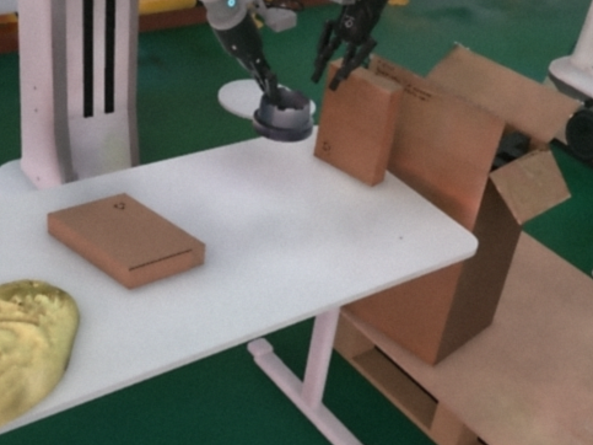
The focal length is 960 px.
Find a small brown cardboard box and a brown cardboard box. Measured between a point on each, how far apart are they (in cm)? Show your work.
Small brown cardboard box: pixel (359, 122), depth ≈ 216.9 cm
Brown cardboard box: pixel (103, 225), depth ≈ 187.0 cm
Gap across the image ≈ 56.6 cm
Depth gap = 216.9 - 187.0 = 29.9 cm
Straight-line distance = √(gap across the image² + depth gap²) = √(56.6² + 29.9²) = 64.0 cm
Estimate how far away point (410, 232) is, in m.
2.093
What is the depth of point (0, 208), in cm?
195.5
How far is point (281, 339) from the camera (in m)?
2.819
